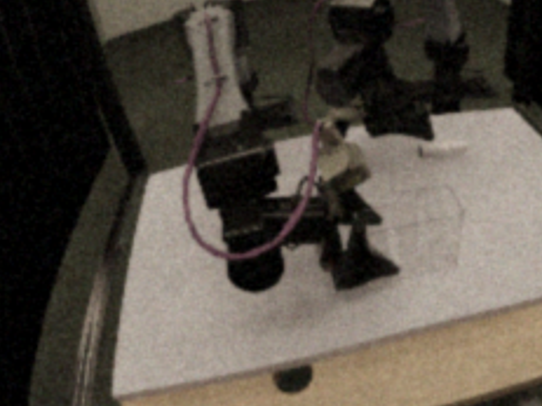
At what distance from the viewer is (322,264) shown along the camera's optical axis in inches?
19.98

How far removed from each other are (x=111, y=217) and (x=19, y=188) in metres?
0.518

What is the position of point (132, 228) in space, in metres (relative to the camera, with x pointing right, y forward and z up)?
(-0.610, 1.859, -0.090)

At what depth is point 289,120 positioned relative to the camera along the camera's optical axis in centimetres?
92.4

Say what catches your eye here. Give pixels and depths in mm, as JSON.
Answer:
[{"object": "clear plastic divided organizer", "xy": [432, 233], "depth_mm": 498}]

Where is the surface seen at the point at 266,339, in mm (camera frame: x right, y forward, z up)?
(-10, 530, -169)

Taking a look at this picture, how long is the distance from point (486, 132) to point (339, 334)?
21.05 inches

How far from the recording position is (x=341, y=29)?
590 mm

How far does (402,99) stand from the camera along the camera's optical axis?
649 mm

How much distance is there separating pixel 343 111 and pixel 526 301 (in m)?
0.407

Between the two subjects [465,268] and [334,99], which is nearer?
[465,268]

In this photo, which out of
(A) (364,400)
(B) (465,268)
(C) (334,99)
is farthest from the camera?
(C) (334,99)

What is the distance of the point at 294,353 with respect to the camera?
0.504m

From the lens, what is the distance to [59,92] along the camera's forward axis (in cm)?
192.3

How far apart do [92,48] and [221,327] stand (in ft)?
5.298

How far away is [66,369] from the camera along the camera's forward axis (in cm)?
136.5

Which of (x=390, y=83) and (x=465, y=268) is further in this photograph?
(x=390, y=83)

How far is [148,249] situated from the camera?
28.47 inches
